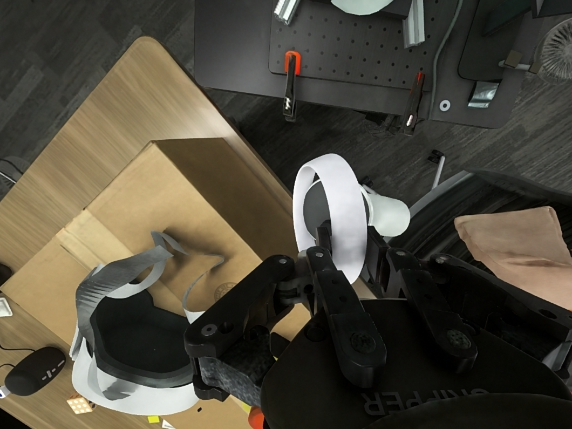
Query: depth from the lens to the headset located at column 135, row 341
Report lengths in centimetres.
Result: It's 36.8 cm away.
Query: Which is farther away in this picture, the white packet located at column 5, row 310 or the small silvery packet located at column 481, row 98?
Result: Looks like the white packet.
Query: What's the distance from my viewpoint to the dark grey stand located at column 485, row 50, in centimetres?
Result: Depth: 42.1 cm.
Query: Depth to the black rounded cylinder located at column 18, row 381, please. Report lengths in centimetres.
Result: The camera is 71.2 cm from the black rounded cylinder located at column 18, row 381.
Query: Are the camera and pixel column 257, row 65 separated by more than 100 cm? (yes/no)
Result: no
